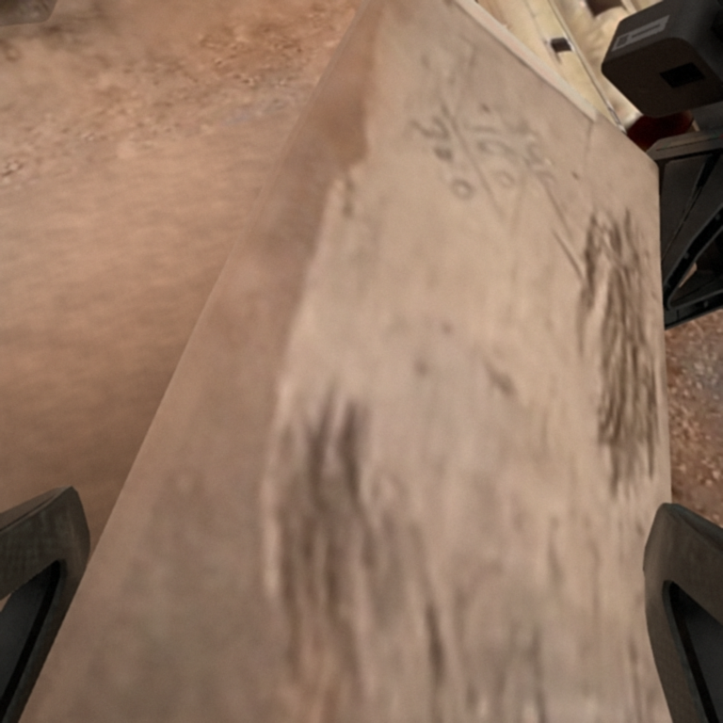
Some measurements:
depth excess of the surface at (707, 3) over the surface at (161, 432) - 5.0 inches
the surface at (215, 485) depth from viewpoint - 3.9 inches
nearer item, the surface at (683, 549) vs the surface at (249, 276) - the surface at (683, 549)
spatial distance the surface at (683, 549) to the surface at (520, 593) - 1.5 inches
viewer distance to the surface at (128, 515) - 3.6 inches
